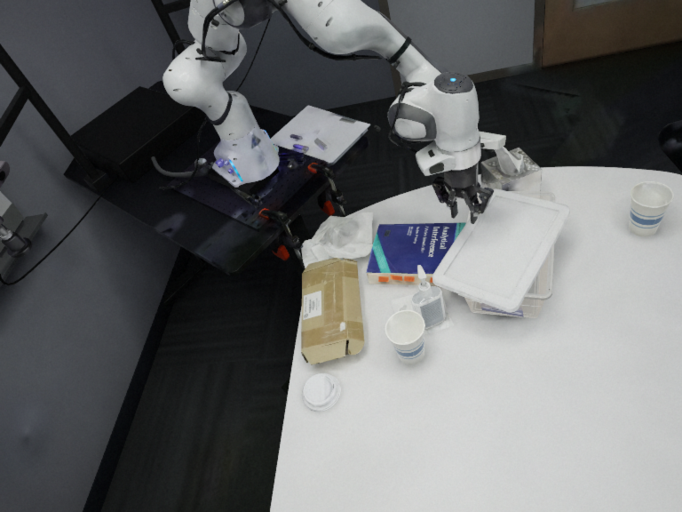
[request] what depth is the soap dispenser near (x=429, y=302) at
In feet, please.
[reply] 3.7
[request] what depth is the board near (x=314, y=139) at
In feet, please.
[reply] 5.2
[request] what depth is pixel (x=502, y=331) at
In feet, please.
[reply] 3.8
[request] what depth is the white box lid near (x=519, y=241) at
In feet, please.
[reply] 3.8
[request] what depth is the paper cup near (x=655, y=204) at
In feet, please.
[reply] 4.0
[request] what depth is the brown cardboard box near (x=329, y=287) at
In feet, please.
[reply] 4.2
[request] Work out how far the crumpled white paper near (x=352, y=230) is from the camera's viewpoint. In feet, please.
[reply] 4.8
